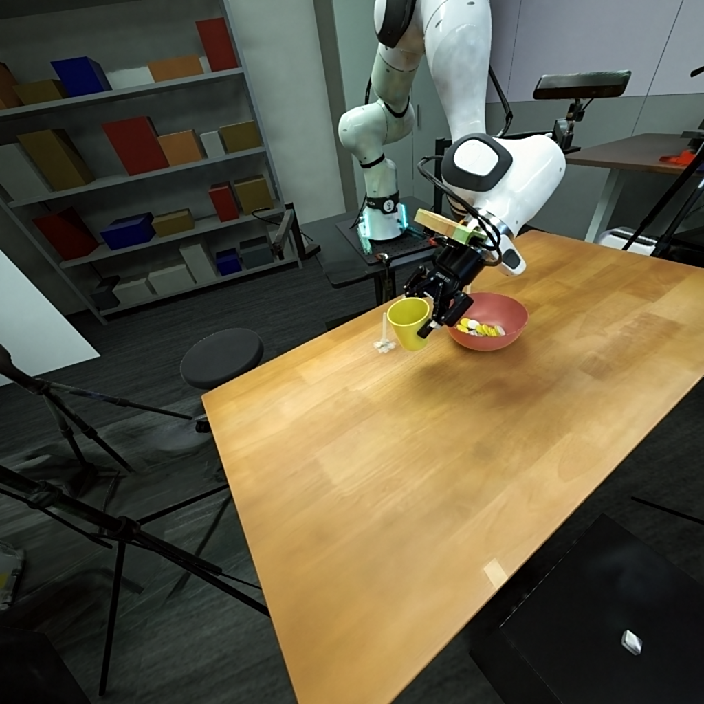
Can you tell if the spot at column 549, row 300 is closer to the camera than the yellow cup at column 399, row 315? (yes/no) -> No.
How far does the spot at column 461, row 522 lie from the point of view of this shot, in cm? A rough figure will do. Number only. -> 42
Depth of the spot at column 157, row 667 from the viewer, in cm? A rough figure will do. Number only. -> 91
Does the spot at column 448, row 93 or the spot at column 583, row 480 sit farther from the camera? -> spot at column 448, row 93
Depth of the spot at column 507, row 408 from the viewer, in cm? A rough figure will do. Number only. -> 54
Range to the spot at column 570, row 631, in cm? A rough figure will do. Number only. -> 49
